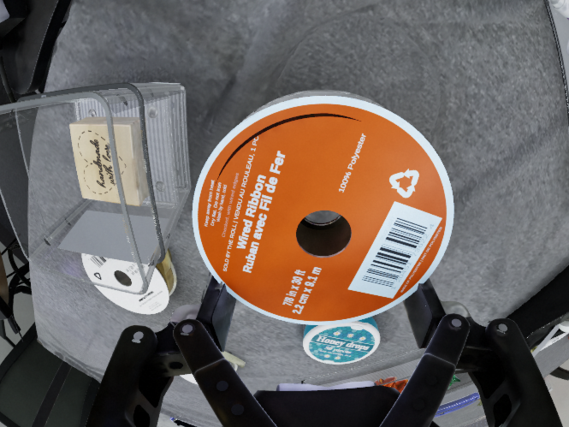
1. What's the distance between the gripper's fingertips and the black tape dispenser at (x=537, y=323)? Give it in centimetres.
Around 29.8 cm
2. For the tool to point directly at the clear box at (x=168, y=139), does it move up or down in the camera picture?
Up
3. How far must I push the gripper forward so the fingertips line up with the clear box at (x=168, y=139)? Give it in centimetres.
Around 3.1 cm
4. Which side of the fingers is the clear box at (x=168, y=139) on, and how far over? Give it in centimetres.
Left by 8.4 cm
